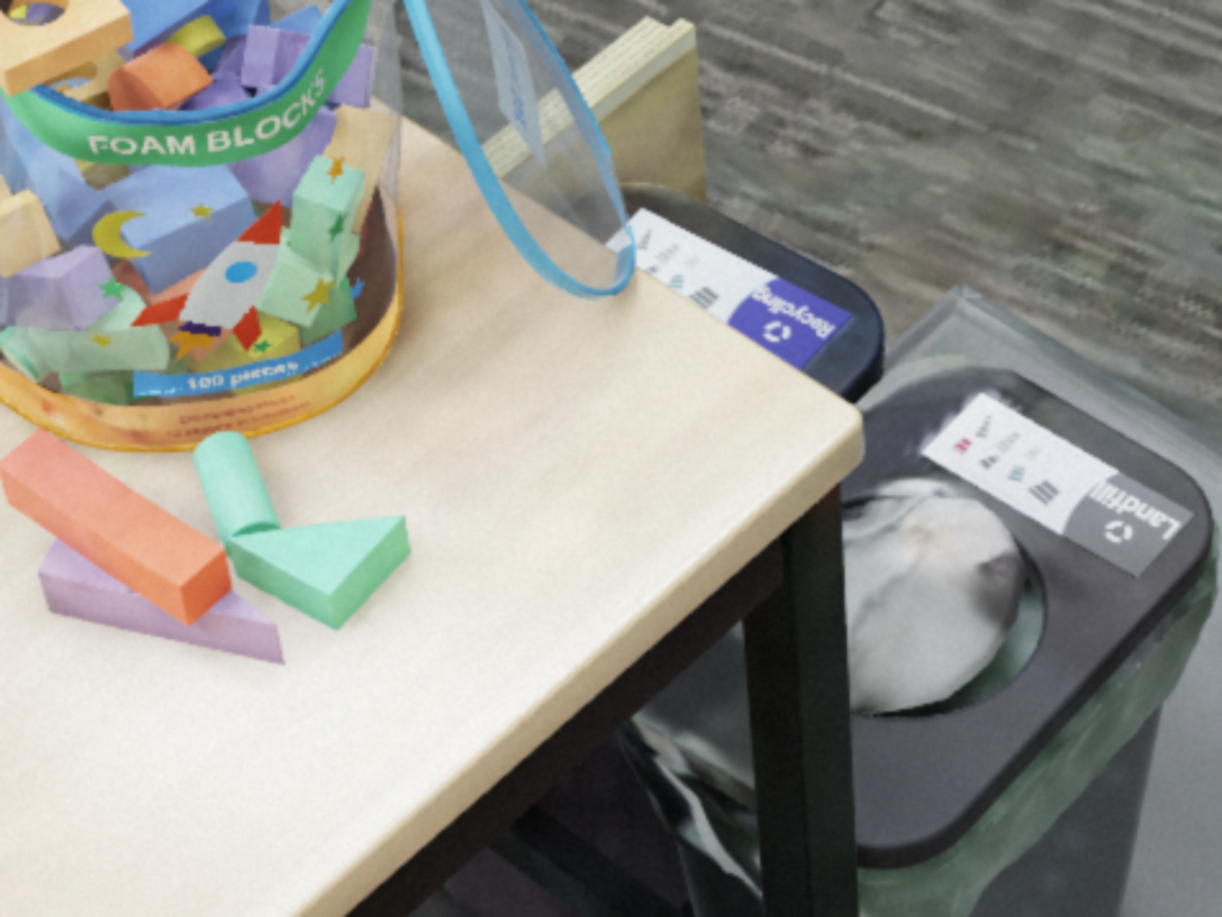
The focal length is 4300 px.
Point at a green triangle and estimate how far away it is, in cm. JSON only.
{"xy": [322, 553], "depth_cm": 250.1}
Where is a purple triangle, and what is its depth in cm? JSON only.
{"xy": [70, 571], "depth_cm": 249.4}
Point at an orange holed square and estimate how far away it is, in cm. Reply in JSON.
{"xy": [6, 44], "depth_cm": 230.5}
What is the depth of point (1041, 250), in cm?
400.8
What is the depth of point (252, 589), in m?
2.531
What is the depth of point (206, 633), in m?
2.492
